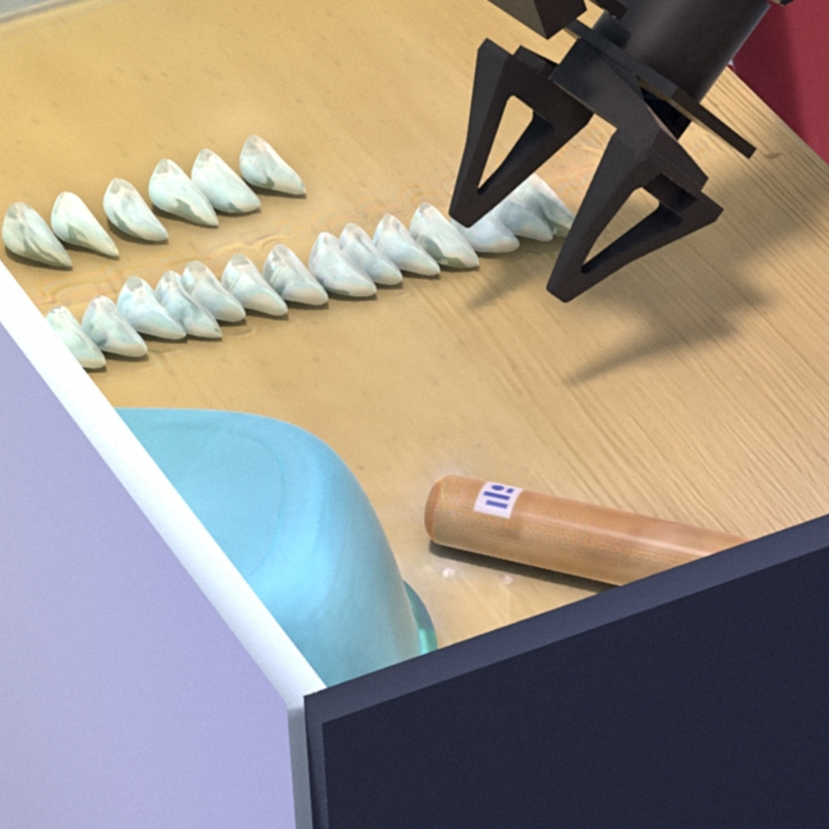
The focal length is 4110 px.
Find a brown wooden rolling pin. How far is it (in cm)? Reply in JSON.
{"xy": [568, 533], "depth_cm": 168.0}
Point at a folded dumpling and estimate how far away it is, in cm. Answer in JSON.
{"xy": [125, 201], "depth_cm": 189.4}
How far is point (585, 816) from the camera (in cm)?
75.7
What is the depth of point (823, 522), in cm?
75.1
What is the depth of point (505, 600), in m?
1.690
